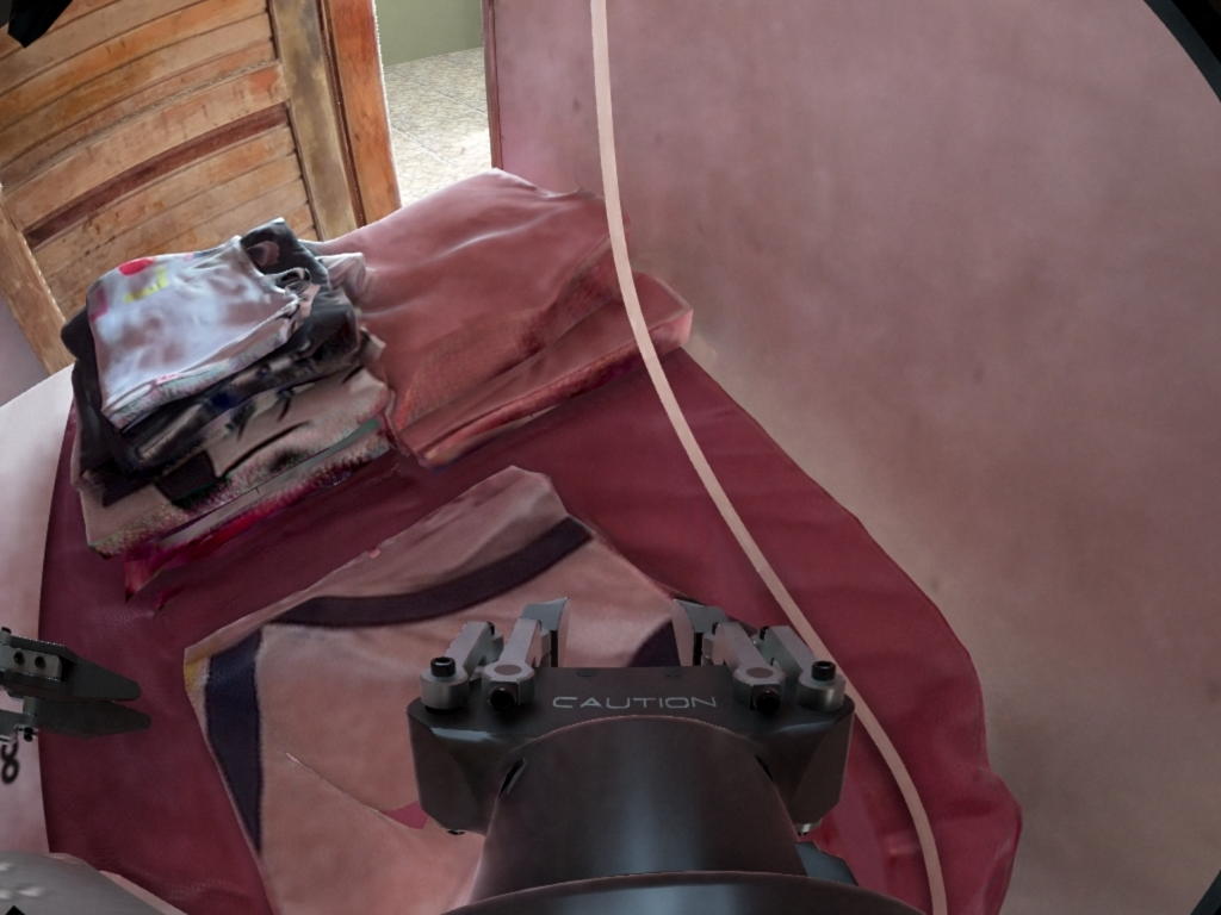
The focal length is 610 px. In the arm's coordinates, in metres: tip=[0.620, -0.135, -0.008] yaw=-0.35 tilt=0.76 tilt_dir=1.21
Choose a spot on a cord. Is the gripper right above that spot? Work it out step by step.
Cord: at (620, 257)
Where the gripper would land: (618, 636)
Error right in the picture ≈ -0.004 m
Error up in the picture ≈ 0.121 m
Picture right, in the arm's axes = (cos(yaw), sin(yaw)) = (cos(-0.35), sin(-0.35)) = (0.939, -0.343)
Picture up, in the arm's axes = (-sin(yaw), cos(yaw)) = (0.343, 0.939)
Move = error right · picture right + error up · picture up = -0.004 · (0.939, -0.343) + 0.121 · (0.343, 0.939) = (0.038, 0.115) m
New position = tip + move = (0.620, -0.135) + (0.038, 0.115) = (0.658, -0.020) m
Distance to move = √(0.038² + 0.115²) = 0.121 m
Lined up (within 0.02 m)? 0.121 ≥ 0.02, so no
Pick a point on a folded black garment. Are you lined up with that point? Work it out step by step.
Folded black garment: at (320, 348)
Where the gripper would land: (618, 636)
Error right in the picture ≈ -0.159 m
Error up in the picture ≈ 0.125 m
Picture right, in the arm's axes = (cos(yaw), sin(yaw)) = (cos(-0.35), sin(-0.35)) = (0.939, -0.343)
Picture up, in the arm's axes = (-sin(yaw), cos(yaw)) = (0.343, 0.939)
Move = error right · picture right + error up · picture up = -0.159 · (0.939, -0.343) + 0.125 · (0.343, 0.939) = (-0.106, 0.172) m
New position = tip + move = (0.620, -0.135) + (-0.106, 0.172) = (0.514, 0.037) m
Distance to move = √((-0.106)² + 0.172²) = 0.202 m
Lined up (within 0.02 m)? 0.202 ≥ 0.02, so no
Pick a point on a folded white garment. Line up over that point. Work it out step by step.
Folded white garment: at (140, 338)
Where the gripper would land: (618, 636)
Error right in the picture ≈ -0.285 m
Error up in the picture ≈ 0.126 m
Picture right, in the arm's axes = (cos(yaw), sin(yaw)) = (cos(-0.35), sin(-0.35)) = (0.939, -0.343)
Picture up, in the arm's axes = (-sin(yaw), cos(yaw)) = (0.343, 0.939)
Move = error right · picture right + error up · picture up = -0.285 · (0.939, -0.343) + 0.126 · (0.343, 0.939) = (-0.224, 0.216) m
New position = tip + move = (0.620, -0.135) + (-0.224, 0.216) = (0.396, 0.081) m
Distance to move = √((-0.224)² + 0.216²) = 0.311 m
Lined up to begin with (within 0.02 m)? 0.311 ≥ 0.02, so no
